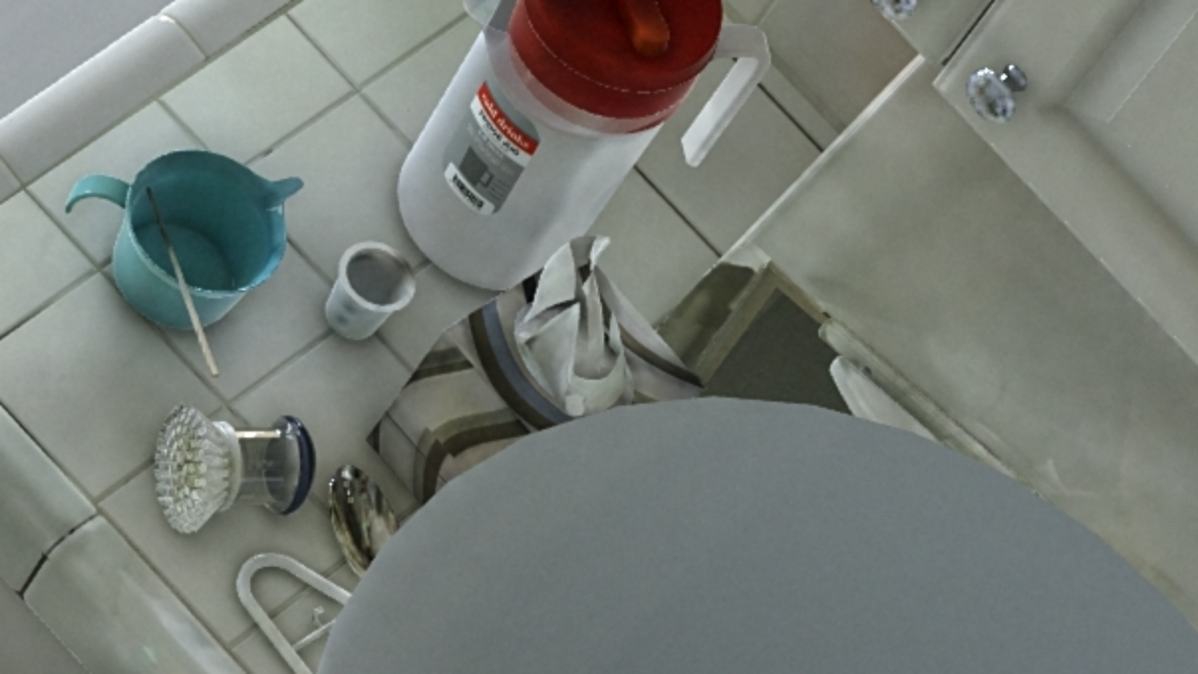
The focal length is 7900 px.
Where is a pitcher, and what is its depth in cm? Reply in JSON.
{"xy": [469, 197], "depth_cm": 455.8}
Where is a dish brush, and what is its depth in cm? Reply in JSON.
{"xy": [255, 460], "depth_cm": 444.1}
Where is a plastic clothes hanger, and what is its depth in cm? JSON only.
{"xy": [344, 595], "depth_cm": 447.4}
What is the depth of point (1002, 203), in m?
4.54
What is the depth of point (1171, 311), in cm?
417.3
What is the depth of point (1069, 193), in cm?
417.8
